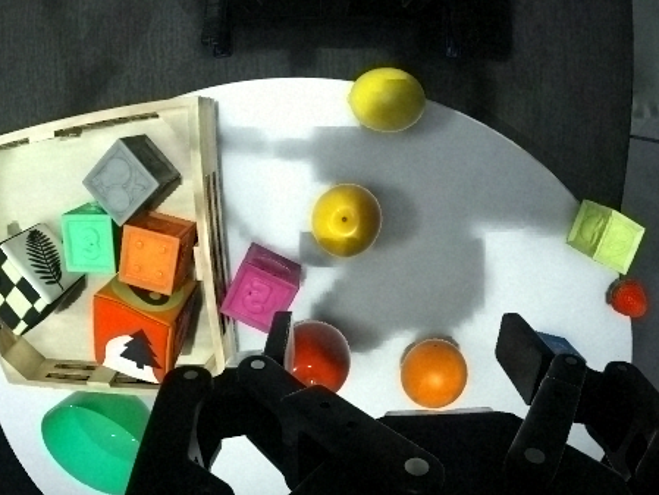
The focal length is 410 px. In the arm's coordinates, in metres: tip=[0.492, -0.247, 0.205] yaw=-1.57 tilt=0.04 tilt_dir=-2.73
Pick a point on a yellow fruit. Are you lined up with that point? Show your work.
Yellow fruit: at (339, 221)
Spot straight below the gripper: (361, 224)
Offset right in the image ≈ -0.017 m
Offset up in the image ≈ 0.001 m
Image right, in the arm's axes = (cos(yaw), sin(yaw)) = (cos(-1.57), sin(-1.57)) = (0.001, -1.000)
Image up, in the arm's axes = (-sin(yaw), cos(yaw)) = (1.000, 0.001)
Move = offset right × image right + offset up × image up = -0.017 × (0.001, -1.000) + 0.001 × (1.000, 0.001) = (0.001, 0.017) m
Target = tip + move = (0.492, -0.247) + (0.001, 0.017) = (0.493, -0.230) m
Length of the move = √(0.001² + 0.017²) = 0.017 m
Lined up (within 0.02 m)? 0.017 < 0.02, so yes
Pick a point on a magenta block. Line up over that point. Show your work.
Magenta block: at (257, 300)
Spot straight below the gripper: (361, 224)
Offset right in the image ≈ -0.086 m
Offset up in the image ≈ -0.070 m
Image right, in the arm's axes = (cos(yaw), sin(yaw)) = (cos(-1.57), sin(-1.57)) = (0.001, -1.000)
Image up, in the arm's axes = (-sin(yaw), cos(yaw)) = (1.000, 0.001)
Move = offset right × image right + offset up × image up = -0.086 × (0.001, -1.000) + (-0.070) × (1.000, 0.001) = (-0.070, 0.086) m
Target = tip + move = (0.492, -0.247) + (-0.070, 0.086) = (0.422, -0.161) m
Length of the move = √((-0.070)² + 0.086²) = 0.111 m
Already lined up (within 0.02 m)? 0.111 ≥ 0.02, so no
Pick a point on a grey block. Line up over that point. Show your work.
Grey block: at (121, 174)
Spot straight below the gripper: (361, 224)
Offset right in the image ≈ -0.196 m
Offset up in the image ≈ 0.045 m
Image right, in the arm's axes = (cos(yaw), sin(yaw)) = (cos(-1.57), sin(-1.57)) = (0.001, -1.000)
Image up, in the arm's axes = (-sin(yaw), cos(yaw)) = (1.000, 0.001)
Move = offset right × image right + offset up × image up = -0.196 × (0.001, -1.000) + 0.045 × (1.000, 0.001) = (0.045, 0.196) m
Target = tip + move = (0.492, -0.247) + (0.045, 0.196) = (0.537, -0.051) m
Length of the move = √(0.045² + 0.196²) = 0.201 m
Already lined up (within 0.02 m)? 0.201 ≥ 0.02, so no
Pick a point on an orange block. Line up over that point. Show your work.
Orange block: at (165, 260)
Spot straight below the gripper: (361, 224)
Offset right in the image ≈ -0.165 m
Offset up in the image ≈ -0.032 m
Image right, in the arm's axes = (cos(yaw), sin(yaw)) = (cos(-1.57), sin(-1.57)) = (0.001, -1.000)
Image up, in the arm's axes = (-sin(yaw), cos(yaw)) = (1.000, 0.001)
Move = offset right × image right + offset up × image up = -0.165 × (0.001, -1.000) + (-0.032) × (1.000, 0.001) = (-0.032, 0.165) m
Target = tip + move = (0.492, -0.247) + (-0.032, 0.165) = (0.460, -0.082) m
Length of the move = √((-0.032)² + 0.165²) = 0.168 m
Already lined up (within 0.02 m)? 0.168 ≥ 0.02, so no
